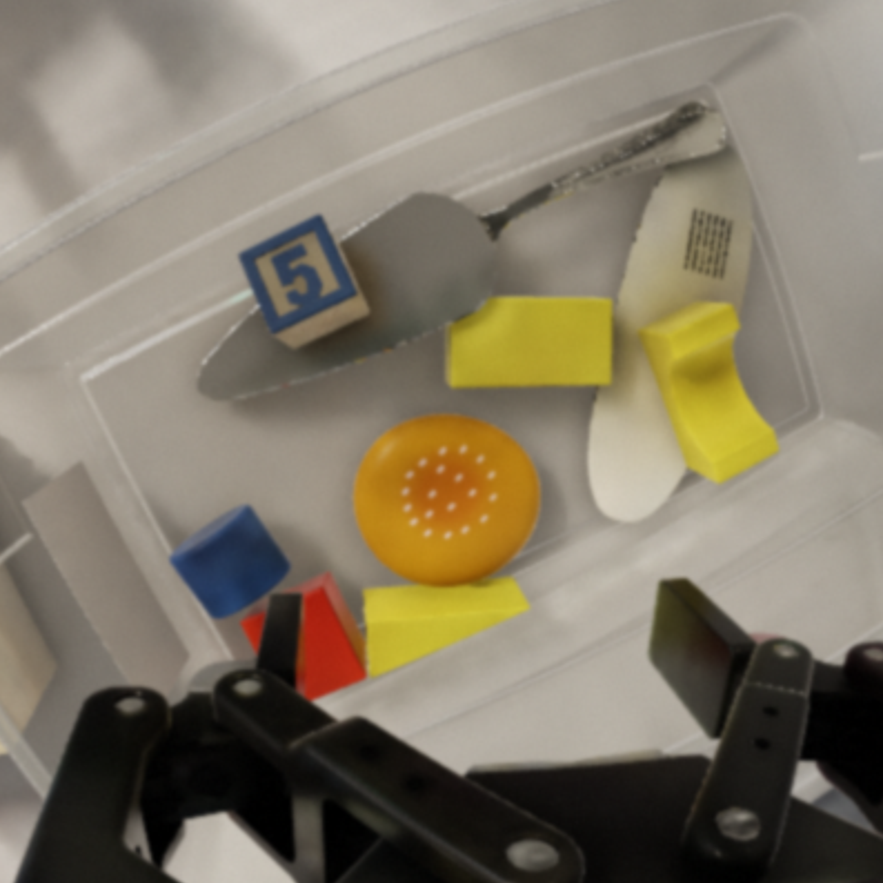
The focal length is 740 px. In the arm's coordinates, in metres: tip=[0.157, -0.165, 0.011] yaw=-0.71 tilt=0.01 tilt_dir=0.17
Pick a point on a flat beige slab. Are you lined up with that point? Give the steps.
Flat beige slab: pixel (692, 219)
Going straight down, the gripper lands at: (427, 495)
Offset right in the picture ≈ 0.105 m
Offset up in the picture ≈ 0.103 m
Picture right, in the arm's axes = (cos(yaw), sin(yaw)) = (cos(-0.71), sin(-0.71)) = (0.758, -0.652)
Picture up, in the arm's axes = (-sin(yaw), cos(yaw)) = (0.652, 0.758)
Move = offset right * picture right + offset up * picture up = 0.105 * (0.758, -0.652) + 0.103 * (0.652, 0.758) = (0.147, 0.010) m
Goal = tip + move = (0.157, -0.165) + (0.147, 0.010) = (0.304, -0.155) m
Distance to move = sqrt(0.147^2 + 0.010^2) = 0.147 m
Lined up (within 0.02 m)? 0.147 >= 0.02, so no
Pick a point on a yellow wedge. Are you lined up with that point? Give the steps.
Yellow wedge: pixel (405, 626)
Going straight down, the gripper lands at: (427, 495)
Offset right in the picture ≈ -0.008 m
Offset up in the picture ≈ -0.045 m
Picture right, in the arm's axes = (cos(yaw), sin(yaw)) = (cos(-0.71), sin(-0.71)) = (0.758, -0.652)
Picture up, in the arm's axes = (-sin(yaw), cos(yaw)) = (0.652, 0.758)
Move = offset right * picture right + offset up * picture up = -0.008 * (0.758, -0.652) + (-0.045) * (0.652, 0.758) = (-0.035, -0.029) m
Goal = tip + move = (0.157, -0.165) + (-0.035, -0.029) = (0.122, -0.194) m
Distance to move = sqrt((-0.035)^2 + (-0.029)^2) = 0.045 m
Lined up (within 0.02 m)? 0.045 >= 0.02, so no
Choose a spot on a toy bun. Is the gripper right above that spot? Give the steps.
Toy bun: pixel (441, 485)
Going straight down, the gripper lands at: (427, 495)
Offset right in the picture ≈ 0.005 m
Offset up in the picture ≈ 0.003 m
Picture right, in the arm's axes = (cos(yaw), sin(yaw)) = (cos(-0.71), sin(-0.71)) = (0.758, -0.652)
Picture up, in the arm's axes = (-sin(yaw), cos(yaw)) = (0.652, 0.758)
Move = offset right * picture right + offset up * picture up = 0.005 * (0.758, -0.652) + 0.003 * (0.652, 0.758) = (0.006, -0.001) m
Goal = tip + move = (0.157, -0.165) + (0.006, -0.001) = (0.163, -0.166) m
Distance to move = sqrt(0.006^2 + (-0.001)^2) = 0.006 m
Lined up (within 0.02 m)? 0.006 < 0.02, so yes
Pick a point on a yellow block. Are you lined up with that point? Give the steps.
Yellow block: pixel (695, 359)
Going straight down, the gripper lands at: (427, 495)
Offset right in the picture ≈ 0.098 m
Offset up in the picture ≈ 0.050 m
Picture right, in the arm's axes = (cos(yaw), sin(yaw)) = (cos(-0.71), sin(-0.71)) = (0.758, -0.652)
Picture up, in the arm's axes = (-sin(yaw), cos(yaw)) = (0.652, 0.758)
Move = offset right * picture right + offset up * picture up = 0.098 * (0.758, -0.652) + 0.050 * (0.652, 0.758) = (0.107, -0.026) m
Goal = tip + move = (0.157, -0.165) + (0.107, -0.026) = (0.264, -0.191) m
Distance to move = sqrt(0.107^2 + (-0.026)^2) = 0.110 m
Lined up (within 0.02 m)? 0.110 >= 0.02, so no
